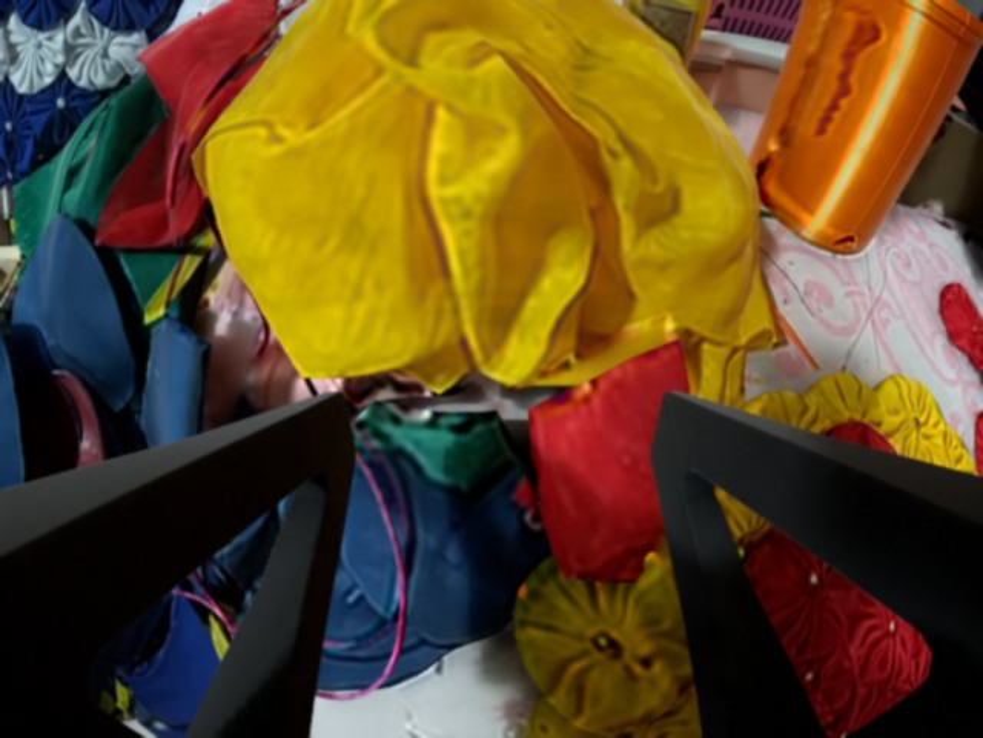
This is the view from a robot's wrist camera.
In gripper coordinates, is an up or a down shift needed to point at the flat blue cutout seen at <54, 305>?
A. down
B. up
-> B.
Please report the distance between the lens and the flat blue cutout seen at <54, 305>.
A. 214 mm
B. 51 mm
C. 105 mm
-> C.
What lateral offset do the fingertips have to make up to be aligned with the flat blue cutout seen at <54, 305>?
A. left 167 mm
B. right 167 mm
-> A.
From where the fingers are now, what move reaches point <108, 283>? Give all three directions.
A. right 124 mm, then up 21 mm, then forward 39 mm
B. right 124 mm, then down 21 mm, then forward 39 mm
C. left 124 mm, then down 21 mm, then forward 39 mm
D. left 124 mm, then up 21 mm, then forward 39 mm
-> D.
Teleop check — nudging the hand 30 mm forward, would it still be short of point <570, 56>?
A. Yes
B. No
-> A.
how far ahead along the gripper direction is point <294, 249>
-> 17 mm.
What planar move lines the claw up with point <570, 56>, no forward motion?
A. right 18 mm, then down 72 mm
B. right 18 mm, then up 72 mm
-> B.
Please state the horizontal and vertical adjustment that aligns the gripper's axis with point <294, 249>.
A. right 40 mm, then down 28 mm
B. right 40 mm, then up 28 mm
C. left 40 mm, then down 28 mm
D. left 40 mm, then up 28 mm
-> D.
